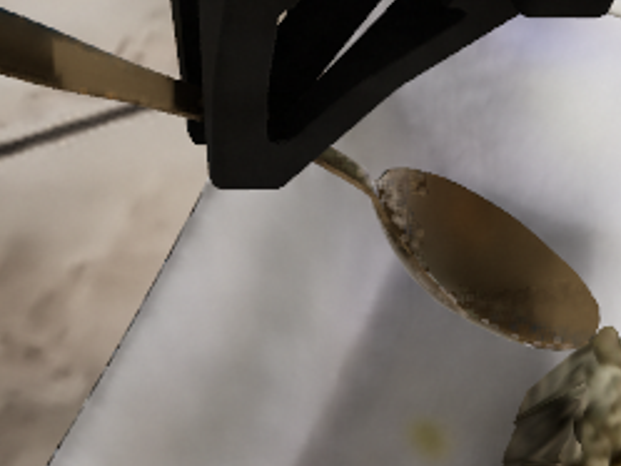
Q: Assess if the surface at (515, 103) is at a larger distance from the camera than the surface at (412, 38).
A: yes
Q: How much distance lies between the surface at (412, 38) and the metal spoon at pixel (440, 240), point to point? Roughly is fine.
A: 9 cm
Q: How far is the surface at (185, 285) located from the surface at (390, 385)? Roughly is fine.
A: 6 cm
